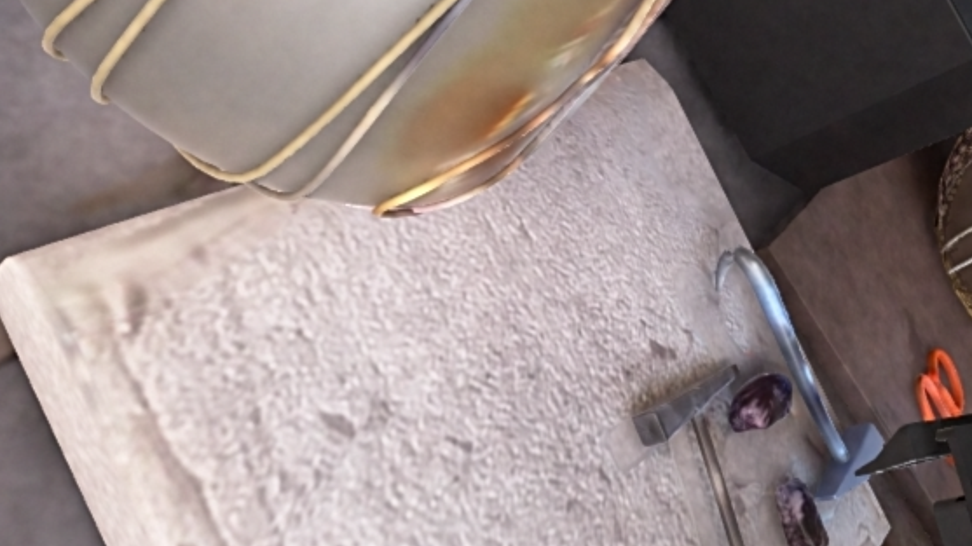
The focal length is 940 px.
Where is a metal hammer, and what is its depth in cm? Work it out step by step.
Position in the image: (848, 449)
Endpoints: (743, 246), (857, 486)
Size in the image = √((857 − 743)² + (486 − 246)²) = 266 px
Physical size ≈ 19.9 cm
Distance = focal length × physical size / size in the image = 940 × 19.9 / 266 = 70.3 cm
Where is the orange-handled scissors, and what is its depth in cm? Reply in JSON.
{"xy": [948, 403], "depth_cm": 93.2}
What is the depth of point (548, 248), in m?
0.597
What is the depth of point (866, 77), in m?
0.752
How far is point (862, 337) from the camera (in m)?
0.882
